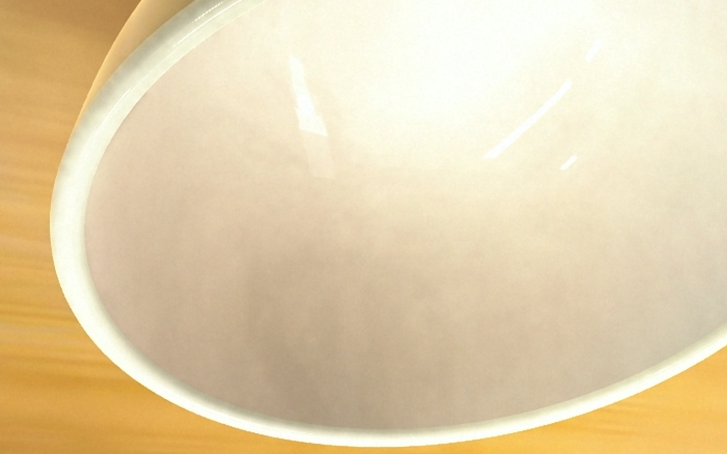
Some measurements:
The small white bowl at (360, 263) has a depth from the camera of 22.1 cm.
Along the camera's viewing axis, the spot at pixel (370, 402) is 20.9 cm out.
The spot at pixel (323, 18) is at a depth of 19.1 cm.
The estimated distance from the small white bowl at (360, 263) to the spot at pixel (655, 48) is 7.6 cm.
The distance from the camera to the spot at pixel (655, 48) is 19.4 cm.
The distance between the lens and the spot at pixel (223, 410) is 19.0 cm.
